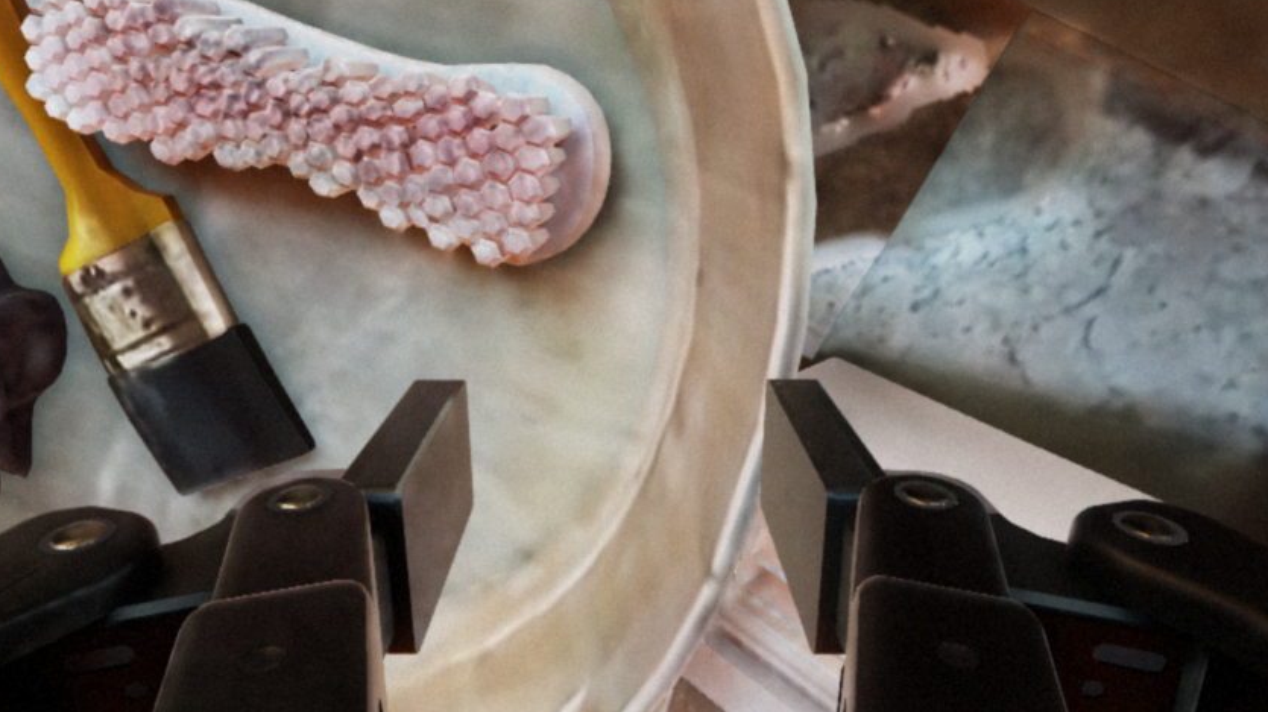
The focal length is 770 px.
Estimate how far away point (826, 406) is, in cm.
10.7
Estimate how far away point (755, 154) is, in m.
0.17
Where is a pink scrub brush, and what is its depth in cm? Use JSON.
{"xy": [173, 46], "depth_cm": 21.2}
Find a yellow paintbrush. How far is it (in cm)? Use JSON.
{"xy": [140, 234], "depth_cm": 25.6}
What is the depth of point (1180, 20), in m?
0.20
